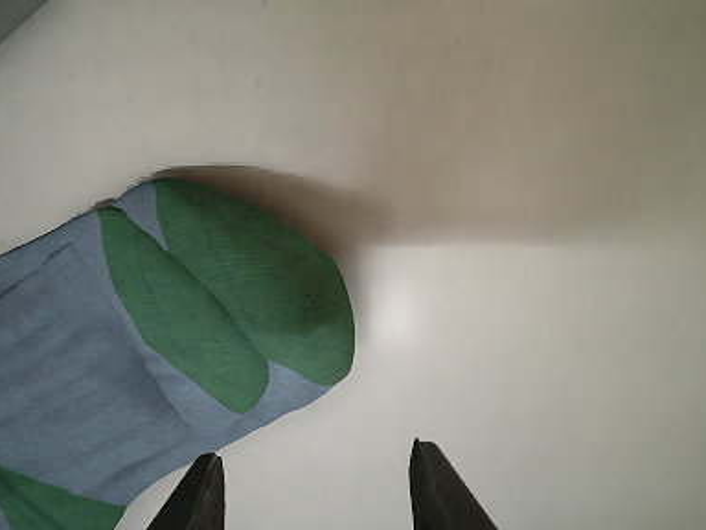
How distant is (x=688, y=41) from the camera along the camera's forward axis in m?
0.139

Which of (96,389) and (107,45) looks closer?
(107,45)

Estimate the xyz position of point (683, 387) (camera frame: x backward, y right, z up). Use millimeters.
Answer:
(-185, 133, -49)

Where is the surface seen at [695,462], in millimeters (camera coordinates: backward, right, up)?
(-201, 150, -87)

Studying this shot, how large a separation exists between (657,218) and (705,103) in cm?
3.8

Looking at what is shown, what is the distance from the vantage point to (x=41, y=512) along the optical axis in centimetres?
17.3

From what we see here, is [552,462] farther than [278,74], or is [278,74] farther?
[552,462]

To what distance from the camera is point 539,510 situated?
0.205m

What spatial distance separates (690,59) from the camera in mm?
141

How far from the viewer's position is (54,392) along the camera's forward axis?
0.156 m

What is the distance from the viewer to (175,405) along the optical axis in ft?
0.536

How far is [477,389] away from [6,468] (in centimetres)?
17.8

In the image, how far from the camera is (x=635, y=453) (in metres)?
0.196

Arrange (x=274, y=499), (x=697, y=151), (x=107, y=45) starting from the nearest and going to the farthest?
1. (x=107, y=45)
2. (x=697, y=151)
3. (x=274, y=499)

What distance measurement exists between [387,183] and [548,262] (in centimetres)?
6.5

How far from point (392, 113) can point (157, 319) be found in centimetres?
9.6

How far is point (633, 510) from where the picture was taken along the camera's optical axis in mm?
209
